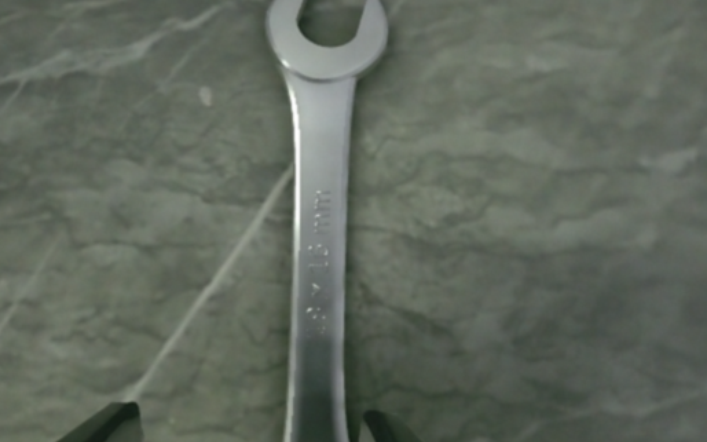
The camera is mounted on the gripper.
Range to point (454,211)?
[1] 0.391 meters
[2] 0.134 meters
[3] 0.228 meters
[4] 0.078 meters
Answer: [3] 0.228 meters
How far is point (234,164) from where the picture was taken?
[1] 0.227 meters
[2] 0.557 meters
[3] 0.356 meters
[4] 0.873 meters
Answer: [1] 0.227 meters
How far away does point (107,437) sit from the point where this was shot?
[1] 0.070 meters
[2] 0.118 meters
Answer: [2] 0.118 meters
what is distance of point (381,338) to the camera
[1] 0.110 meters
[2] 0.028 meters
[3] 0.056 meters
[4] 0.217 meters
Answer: [4] 0.217 meters
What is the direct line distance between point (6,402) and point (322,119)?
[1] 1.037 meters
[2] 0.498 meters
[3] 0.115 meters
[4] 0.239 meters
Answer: [3] 0.115 meters
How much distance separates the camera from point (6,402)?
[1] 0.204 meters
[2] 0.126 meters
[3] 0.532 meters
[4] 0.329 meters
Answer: [1] 0.204 meters
